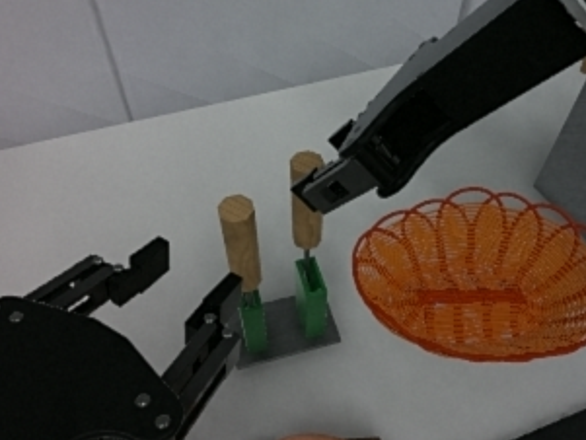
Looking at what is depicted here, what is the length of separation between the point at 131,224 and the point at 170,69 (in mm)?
170

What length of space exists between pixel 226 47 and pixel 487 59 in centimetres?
38.7

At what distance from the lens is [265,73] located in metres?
0.534

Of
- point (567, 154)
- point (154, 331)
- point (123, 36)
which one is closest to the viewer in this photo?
point (154, 331)

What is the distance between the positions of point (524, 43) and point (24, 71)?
44.9 cm

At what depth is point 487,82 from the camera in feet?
0.522

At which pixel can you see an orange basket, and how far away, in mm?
[540, 265], 379 mm

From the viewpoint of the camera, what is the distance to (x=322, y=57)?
543 mm

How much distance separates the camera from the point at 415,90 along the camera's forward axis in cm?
17.5

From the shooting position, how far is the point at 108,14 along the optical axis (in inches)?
17.00

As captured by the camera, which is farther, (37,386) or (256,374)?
(256,374)

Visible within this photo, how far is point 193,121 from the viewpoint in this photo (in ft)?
1.704

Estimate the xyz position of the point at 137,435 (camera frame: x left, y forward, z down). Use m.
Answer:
(0.047, 0.155, 0.065)

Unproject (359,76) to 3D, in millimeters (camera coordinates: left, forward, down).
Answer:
(-78, 568, -170)

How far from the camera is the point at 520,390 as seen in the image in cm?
33.5

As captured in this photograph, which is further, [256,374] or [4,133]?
[4,133]

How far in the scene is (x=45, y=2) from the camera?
410 millimetres

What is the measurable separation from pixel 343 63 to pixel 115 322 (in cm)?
37.2
